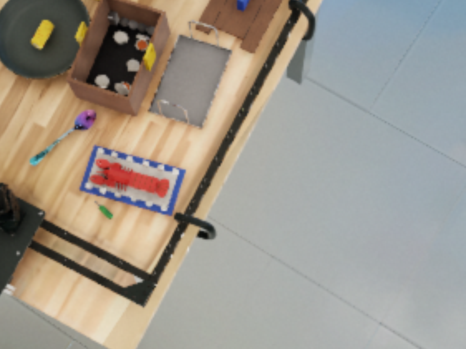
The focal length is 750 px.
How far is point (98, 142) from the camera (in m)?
1.821
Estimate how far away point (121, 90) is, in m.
1.802
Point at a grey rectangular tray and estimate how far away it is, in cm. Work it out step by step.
Location: (191, 72)
Opposite edges: (167, 64), (218, 85)
Apparent size = sqrt((218 - 167)^2 + (85 - 64)^2) = 55 px
Physical size: about 13.7 cm
Depth = focal length * physical size / apparent size = 750 * 13.7 / 55 = 186.8 cm
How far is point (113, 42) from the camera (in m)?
1.860
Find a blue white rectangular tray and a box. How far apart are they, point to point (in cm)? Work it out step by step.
Blue white rectangular tray: pixel (158, 170), depth: about 177.7 cm
Box: pixel (110, 10), depth: about 183.5 cm
Offset in the image plane: about 41.2 cm
Depth offset = 183.5 - 177.7 = 5.8 cm
Straight-line distance = sqrt(offset in the image plane^2 + depth offset^2) = sqrt(41.2^2 + 5.8^2) = 41.6 cm
